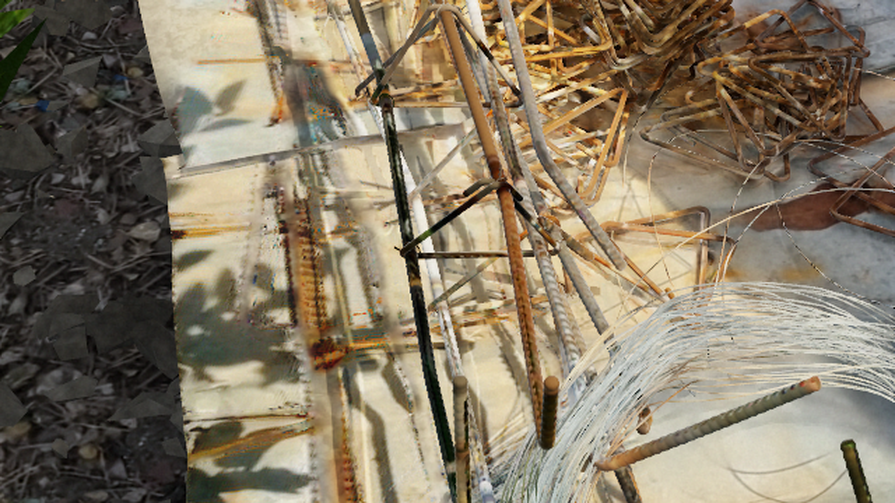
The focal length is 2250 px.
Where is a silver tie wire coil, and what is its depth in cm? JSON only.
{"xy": [616, 370], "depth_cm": 167.5}
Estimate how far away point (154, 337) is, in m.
3.123
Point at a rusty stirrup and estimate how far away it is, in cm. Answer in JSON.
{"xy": [604, 39], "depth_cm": 205.1}
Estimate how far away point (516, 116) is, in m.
2.073
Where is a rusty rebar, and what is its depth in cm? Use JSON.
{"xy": [540, 391], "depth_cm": 154.3}
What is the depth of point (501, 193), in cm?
167.9
